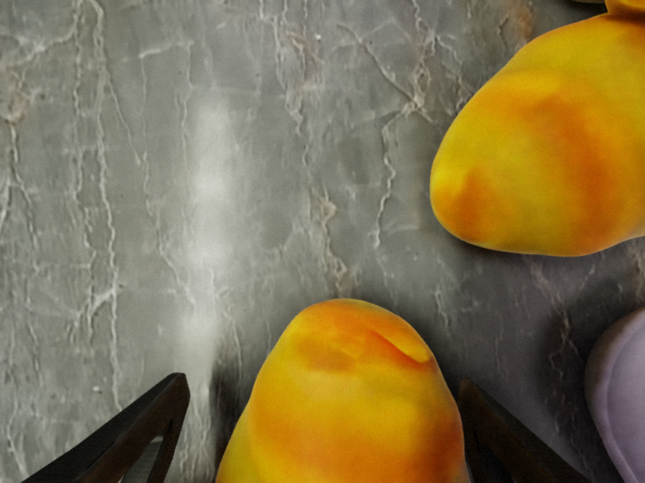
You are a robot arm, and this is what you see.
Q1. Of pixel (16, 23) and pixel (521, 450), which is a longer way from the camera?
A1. pixel (16, 23)

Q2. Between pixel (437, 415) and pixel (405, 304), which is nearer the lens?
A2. pixel (437, 415)

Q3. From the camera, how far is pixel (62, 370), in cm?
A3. 11.1

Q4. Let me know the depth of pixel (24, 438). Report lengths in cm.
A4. 11.0

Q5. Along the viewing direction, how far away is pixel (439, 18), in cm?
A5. 11.3

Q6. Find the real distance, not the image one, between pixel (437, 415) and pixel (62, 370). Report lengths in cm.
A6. 13.7

